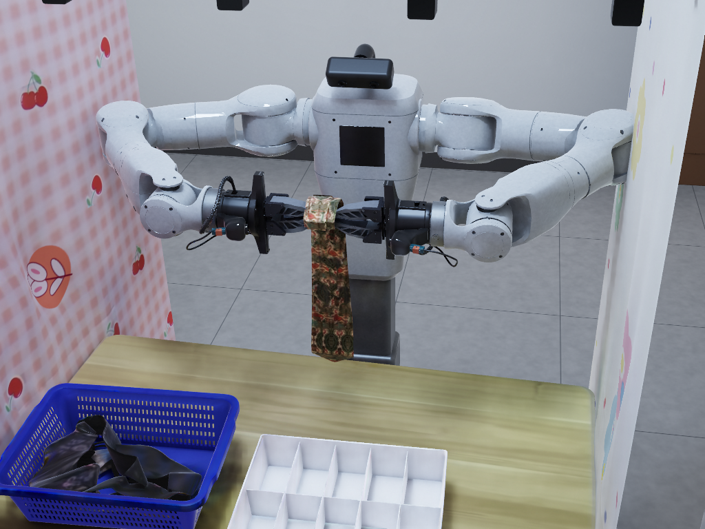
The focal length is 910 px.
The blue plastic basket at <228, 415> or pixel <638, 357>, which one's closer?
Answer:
Pixel <638, 357>
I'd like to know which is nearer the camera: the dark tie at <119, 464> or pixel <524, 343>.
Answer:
The dark tie at <119, 464>
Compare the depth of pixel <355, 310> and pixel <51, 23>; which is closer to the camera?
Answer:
Pixel <51, 23>
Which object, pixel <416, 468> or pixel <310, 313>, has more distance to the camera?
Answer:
Pixel <310, 313>
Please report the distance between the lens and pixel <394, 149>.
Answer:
1.77 metres
